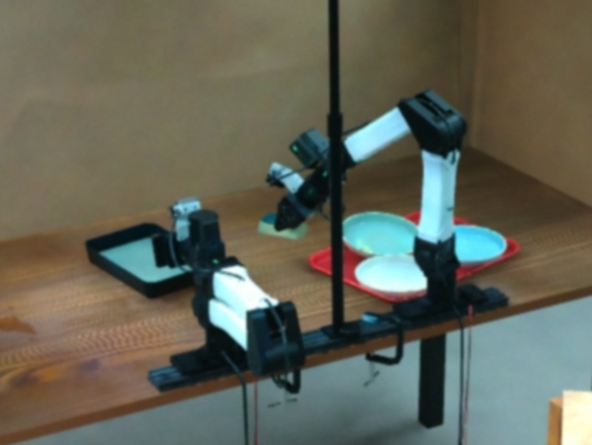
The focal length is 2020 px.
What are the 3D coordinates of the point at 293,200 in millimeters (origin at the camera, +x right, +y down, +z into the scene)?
(-6, -46, 4245)

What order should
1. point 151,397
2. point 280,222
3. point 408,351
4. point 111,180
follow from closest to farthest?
point 151,397 < point 280,222 < point 111,180 < point 408,351

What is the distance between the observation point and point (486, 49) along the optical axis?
4892 millimetres

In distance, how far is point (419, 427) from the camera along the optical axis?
17.133ft

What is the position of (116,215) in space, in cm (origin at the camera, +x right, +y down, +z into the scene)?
(-40.9, -1.6, 463.1)

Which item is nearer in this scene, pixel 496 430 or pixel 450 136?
pixel 450 136

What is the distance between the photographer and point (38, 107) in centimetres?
444.2

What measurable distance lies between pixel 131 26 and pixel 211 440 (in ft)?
3.98

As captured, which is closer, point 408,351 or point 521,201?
point 521,201

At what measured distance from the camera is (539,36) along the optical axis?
4.72 m

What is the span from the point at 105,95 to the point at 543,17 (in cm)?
103.1

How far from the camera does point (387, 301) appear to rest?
4.22 meters

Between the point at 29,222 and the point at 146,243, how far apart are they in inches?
10.80

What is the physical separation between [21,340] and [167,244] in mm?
367

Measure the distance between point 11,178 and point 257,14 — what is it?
2.210 feet

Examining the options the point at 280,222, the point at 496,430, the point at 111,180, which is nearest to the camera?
the point at 280,222

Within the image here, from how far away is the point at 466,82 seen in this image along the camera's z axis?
495.2cm

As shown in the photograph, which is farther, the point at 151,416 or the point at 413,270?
the point at 151,416

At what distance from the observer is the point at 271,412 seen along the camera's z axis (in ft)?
17.38

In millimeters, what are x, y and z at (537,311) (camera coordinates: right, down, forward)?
(699, 257, 5828)

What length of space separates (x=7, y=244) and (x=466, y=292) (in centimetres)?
105.2

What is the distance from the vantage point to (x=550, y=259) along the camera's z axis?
441.8cm

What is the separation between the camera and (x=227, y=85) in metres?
4.65
